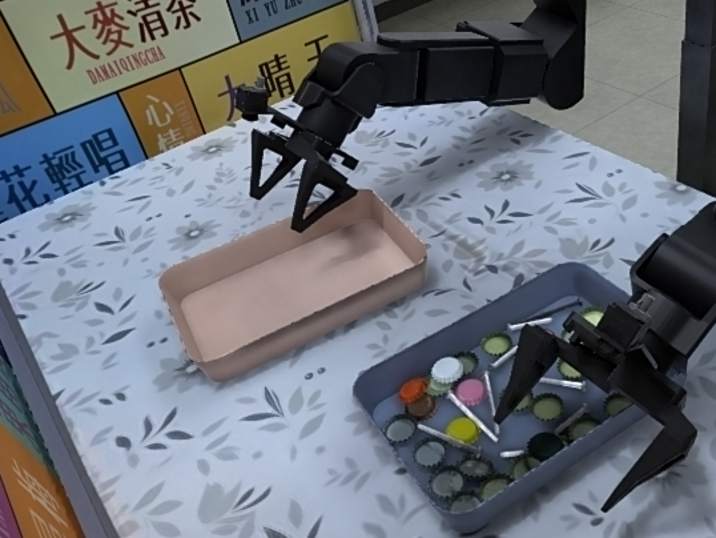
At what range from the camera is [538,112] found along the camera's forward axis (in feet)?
8.48

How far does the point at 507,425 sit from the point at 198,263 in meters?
0.43

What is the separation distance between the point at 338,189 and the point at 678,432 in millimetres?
465

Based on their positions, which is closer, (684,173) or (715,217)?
(715,217)

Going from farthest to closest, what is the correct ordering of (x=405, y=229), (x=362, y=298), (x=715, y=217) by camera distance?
(x=405, y=229) → (x=362, y=298) → (x=715, y=217)

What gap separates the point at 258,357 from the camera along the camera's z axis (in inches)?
30.52

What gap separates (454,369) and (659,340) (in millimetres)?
224

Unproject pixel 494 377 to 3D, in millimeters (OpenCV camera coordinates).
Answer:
(128, 103, 692)

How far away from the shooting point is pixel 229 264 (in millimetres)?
913

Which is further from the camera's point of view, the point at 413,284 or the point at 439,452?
the point at 413,284

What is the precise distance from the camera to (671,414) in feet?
1.60

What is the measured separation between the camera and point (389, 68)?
84.3 centimetres

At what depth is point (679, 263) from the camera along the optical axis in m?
0.53

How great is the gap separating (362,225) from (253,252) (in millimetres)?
134

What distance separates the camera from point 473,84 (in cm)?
91.5

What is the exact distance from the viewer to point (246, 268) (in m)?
0.92

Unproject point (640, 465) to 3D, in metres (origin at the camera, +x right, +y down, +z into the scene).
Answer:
(0.195, 0.137, 0.493)
